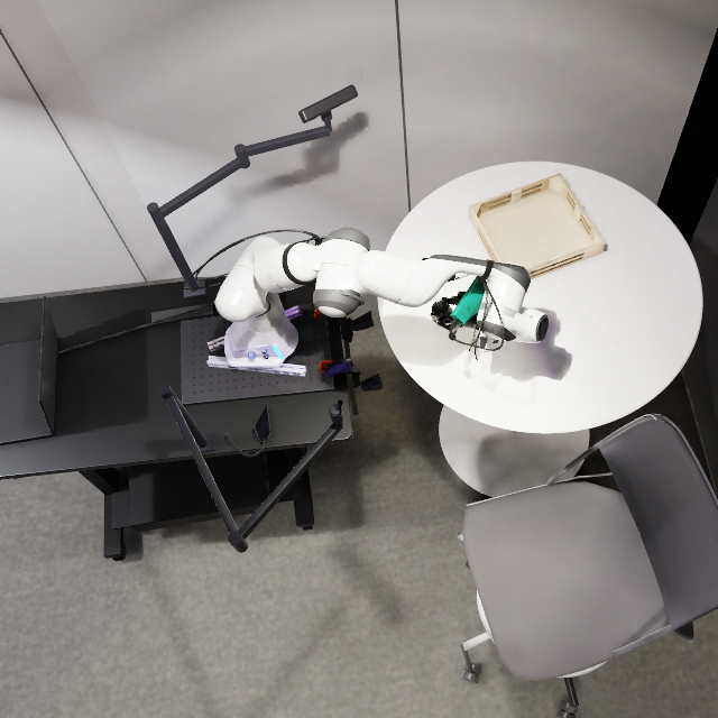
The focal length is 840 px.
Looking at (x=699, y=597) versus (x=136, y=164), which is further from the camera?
(x=136, y=164)

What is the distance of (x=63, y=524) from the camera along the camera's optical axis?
3.36 m

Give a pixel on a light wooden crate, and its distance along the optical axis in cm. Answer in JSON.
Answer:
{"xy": [528, 213], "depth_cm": 252.9}

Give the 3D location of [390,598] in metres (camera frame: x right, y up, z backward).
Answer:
(0.118, -0.884, -3.101)

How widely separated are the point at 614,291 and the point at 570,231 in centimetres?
23.3

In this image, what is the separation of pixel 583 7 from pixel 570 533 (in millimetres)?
1523

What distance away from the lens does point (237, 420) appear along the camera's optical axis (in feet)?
8.11

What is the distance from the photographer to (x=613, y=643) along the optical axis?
221.7 centimetres

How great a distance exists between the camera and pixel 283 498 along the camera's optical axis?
3.20 metres

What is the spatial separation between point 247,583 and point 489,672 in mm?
944

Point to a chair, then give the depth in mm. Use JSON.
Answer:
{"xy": [656, 553], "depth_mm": 2082}

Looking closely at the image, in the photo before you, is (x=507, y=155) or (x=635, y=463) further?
(x=507, y=155)

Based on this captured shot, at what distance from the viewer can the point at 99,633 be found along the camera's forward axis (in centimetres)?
314.9

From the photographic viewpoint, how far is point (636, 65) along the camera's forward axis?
2.65 m

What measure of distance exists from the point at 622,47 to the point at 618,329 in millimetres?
919

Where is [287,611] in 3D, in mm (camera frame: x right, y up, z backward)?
(-264, -938, -3116)

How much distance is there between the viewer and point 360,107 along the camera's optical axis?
9.366 ft

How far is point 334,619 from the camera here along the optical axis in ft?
10.12

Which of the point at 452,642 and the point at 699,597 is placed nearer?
the point at 699,597
